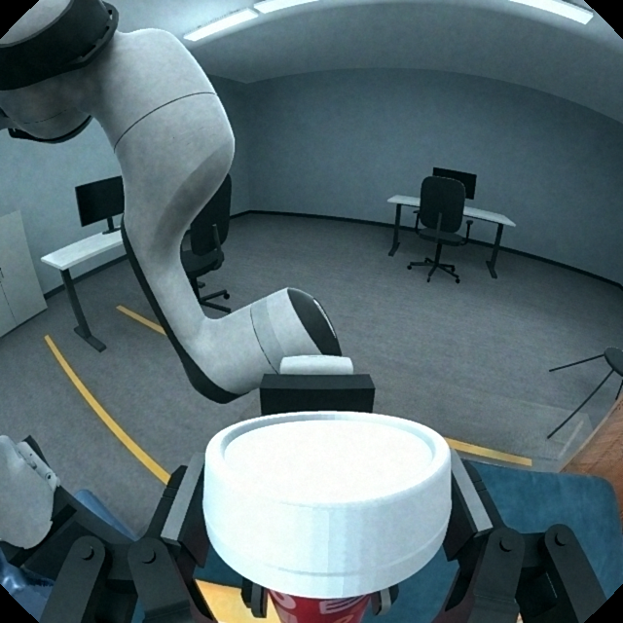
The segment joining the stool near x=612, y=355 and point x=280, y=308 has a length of 76 inches.
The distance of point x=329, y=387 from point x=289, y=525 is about 7 inches.
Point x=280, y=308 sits 11 inches from the camera.
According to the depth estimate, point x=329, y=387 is 8 inches from the camera.
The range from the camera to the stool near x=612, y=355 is 38 inches.
